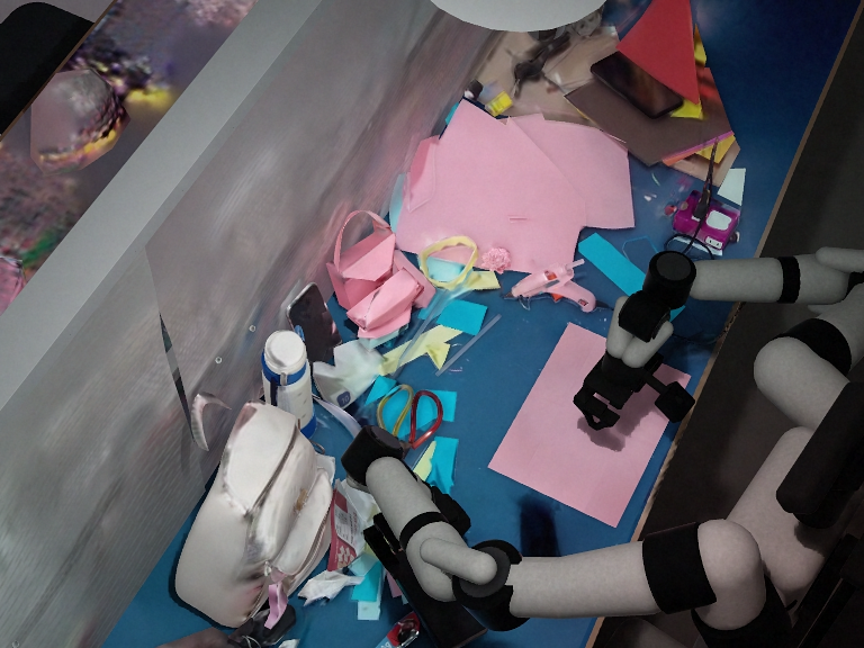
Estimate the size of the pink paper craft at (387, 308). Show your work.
Physical size ≈ 12.0 cm
Edge pixels: (357, 333), (418, 284)
Apparent size = sqrt((418 - 357)^2 + (333 - 284)^2) = 78 px
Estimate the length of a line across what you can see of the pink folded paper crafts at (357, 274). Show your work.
Physical size ≈ 16.0 cm
Edge pixels: (344, 307), (381, 217)
Apparent size = sqrt((381 - 344)^2 + (307 - 217)^2) = 97 px
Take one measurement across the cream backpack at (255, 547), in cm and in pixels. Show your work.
Physical size ≈ 29.0 cm
Edge pixels: (223, 625), (302, 434)
Apparent size = sqrt((302 - 223)^2 + (625 - 434)^2) = 207 px
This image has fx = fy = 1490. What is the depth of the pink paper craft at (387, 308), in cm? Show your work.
Depth = focal length * physical size / apparent size = 1490 * 12.0 / 78 = 229.2 cm
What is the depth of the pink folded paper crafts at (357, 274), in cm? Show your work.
Depth = focal length * physical size / apparent size = 1490 * 16.0 / 97 = 245.8 cm
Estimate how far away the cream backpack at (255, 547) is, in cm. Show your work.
Depth = focal length * physical size / apparent size = 1490 * 29.0 / 207 = 208.7 cm
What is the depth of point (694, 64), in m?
2.688
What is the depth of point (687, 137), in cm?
259.5
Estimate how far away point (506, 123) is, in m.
2.572
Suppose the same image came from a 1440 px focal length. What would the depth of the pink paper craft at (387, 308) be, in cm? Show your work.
Depth = focal length * physical size / apparent size = 1440 * 12.0 / 78 = 221.5 cm
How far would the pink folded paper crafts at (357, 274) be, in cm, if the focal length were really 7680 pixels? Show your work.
Depth = focal length * physical size / apparent size = 7680 * 16.0 / 97 = 1266.8 cm
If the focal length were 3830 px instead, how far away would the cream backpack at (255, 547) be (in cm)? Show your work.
Depth = focal length * physical size / apparent size = 3830 * 29.0 / 207 = 536.6 cm
